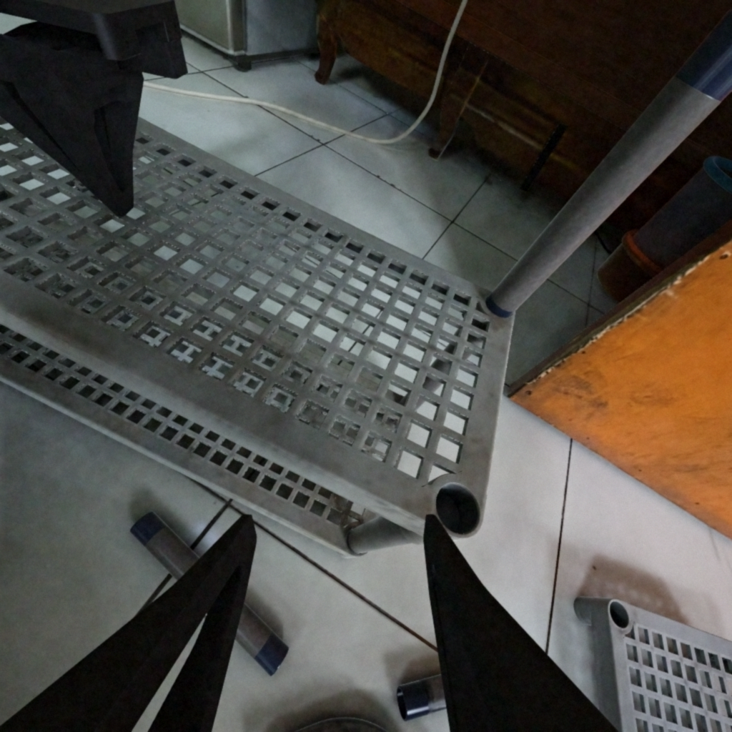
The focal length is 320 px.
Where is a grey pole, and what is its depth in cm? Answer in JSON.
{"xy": [664, 126], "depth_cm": 15.4}
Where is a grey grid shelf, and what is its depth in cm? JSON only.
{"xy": [43, 392], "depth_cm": 33.3}
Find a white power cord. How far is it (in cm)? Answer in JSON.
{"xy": [427, 108], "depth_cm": 89.2}
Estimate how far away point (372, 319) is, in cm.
22.8
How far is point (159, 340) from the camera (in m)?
0.400
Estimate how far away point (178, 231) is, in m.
0.226
